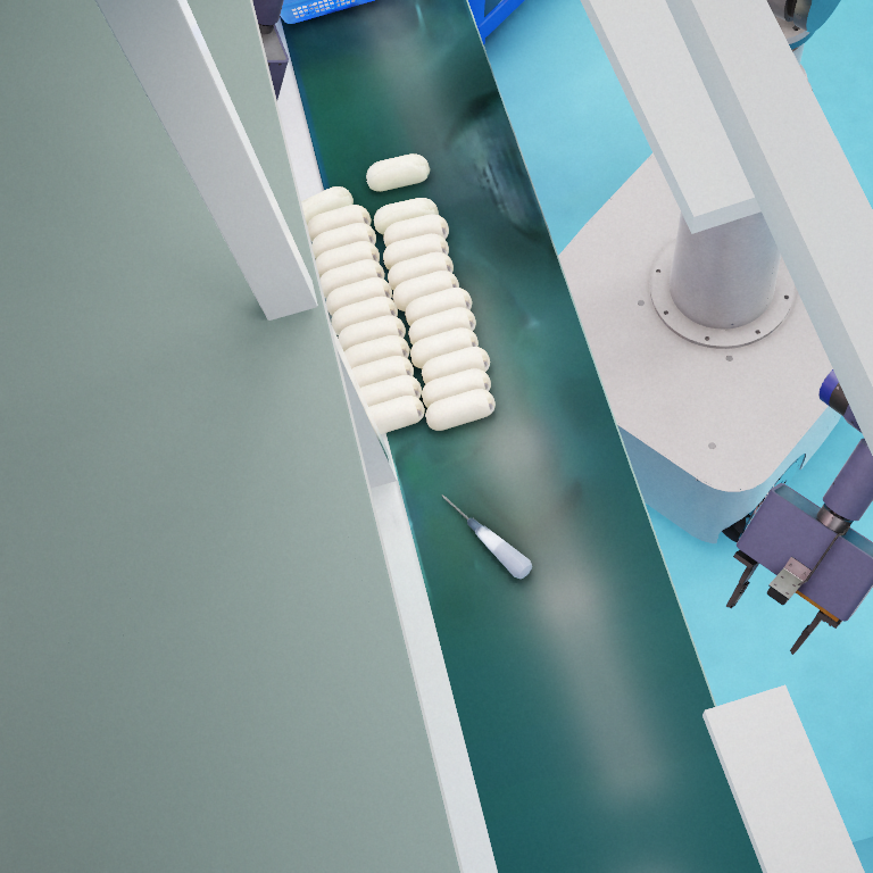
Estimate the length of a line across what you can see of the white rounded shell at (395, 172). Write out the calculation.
True size ≈ 9.5 cm
Endpoints: (366, 179), (428, 165)
Apparent size = √((428 - 366)² + (179 - 165)²) = 64 px
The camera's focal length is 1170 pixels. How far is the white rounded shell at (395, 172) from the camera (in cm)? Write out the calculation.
Distance from the camera = focal length · true size / apparent size = 1170 · 9.5 / 64 = 173.7 cm
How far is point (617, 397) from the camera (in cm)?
202.2
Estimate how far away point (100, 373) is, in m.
1.149
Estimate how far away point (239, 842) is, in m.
0.948
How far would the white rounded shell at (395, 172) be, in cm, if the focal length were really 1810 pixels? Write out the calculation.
Distance from the camera = focal length · true size / apparent size = 1810 · 9.5 / 64 = 268.7 cm
